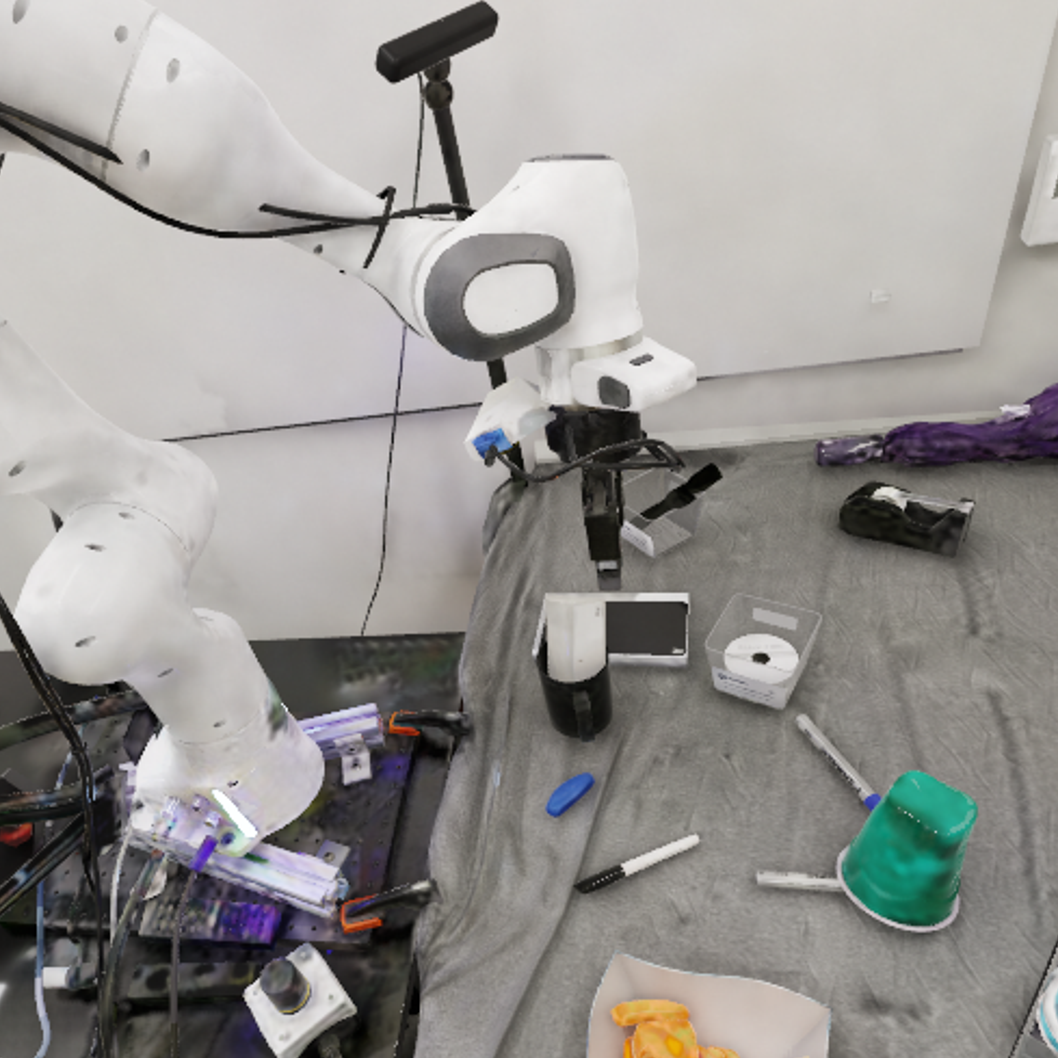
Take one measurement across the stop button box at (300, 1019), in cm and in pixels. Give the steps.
True size ~ 7.8 cm
Endpoints: (267, 1040), (345, 991)
Size in the image = sqrt((345 - 267)**2 + (1040 - 991)**2) = 92 px
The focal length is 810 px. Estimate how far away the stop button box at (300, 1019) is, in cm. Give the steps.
Depth = focal length * true size / size in the image = 810 * 7.8 / 92 = 68.7 cm
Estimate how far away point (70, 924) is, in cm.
89.4
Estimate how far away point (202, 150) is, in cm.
49.6
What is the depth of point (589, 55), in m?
1.01
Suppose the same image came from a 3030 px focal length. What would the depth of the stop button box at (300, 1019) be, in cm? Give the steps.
Depth = focal length * true size / size in the image = 3030 * 7.8 / 92 = 256.9 cm
